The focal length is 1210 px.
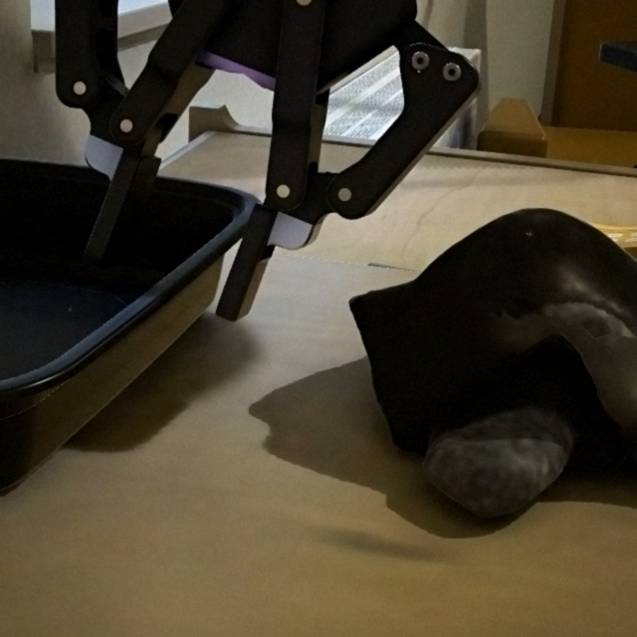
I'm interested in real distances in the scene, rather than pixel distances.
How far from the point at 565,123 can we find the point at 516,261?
1.999 meters

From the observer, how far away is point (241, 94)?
1.221 m

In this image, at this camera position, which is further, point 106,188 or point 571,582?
point 106,188

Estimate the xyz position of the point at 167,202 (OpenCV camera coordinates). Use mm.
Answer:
(-61, -47, 490)

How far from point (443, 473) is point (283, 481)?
48 millimetres

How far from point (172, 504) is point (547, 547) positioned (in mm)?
103

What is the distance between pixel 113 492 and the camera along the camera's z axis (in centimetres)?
33.8

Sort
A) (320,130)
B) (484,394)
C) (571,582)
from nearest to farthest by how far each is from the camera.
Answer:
1. (571,582)
2. (484,394)
3. (320,130)

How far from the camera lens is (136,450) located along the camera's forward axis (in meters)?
0.362

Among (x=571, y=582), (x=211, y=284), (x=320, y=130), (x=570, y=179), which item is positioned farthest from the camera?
(x=570, y=179)

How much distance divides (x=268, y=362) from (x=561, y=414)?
0.119m

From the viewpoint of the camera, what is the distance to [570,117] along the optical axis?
227.3 centimetres

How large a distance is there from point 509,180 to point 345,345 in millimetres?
405

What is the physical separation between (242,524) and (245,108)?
0.954 meters

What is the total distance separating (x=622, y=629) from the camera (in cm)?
29.0

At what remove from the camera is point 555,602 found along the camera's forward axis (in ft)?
0.980

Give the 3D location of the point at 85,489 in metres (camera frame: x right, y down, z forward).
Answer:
(-0.065, 0.048, 0.338)

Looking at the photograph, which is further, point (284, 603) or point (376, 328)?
point (376, 328)

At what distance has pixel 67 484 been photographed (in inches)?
13.41

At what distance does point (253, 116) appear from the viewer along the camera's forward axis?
49.84 inches

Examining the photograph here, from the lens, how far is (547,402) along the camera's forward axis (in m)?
0.349

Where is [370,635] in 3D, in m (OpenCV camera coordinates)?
(0.012, 0.074, 0.282)
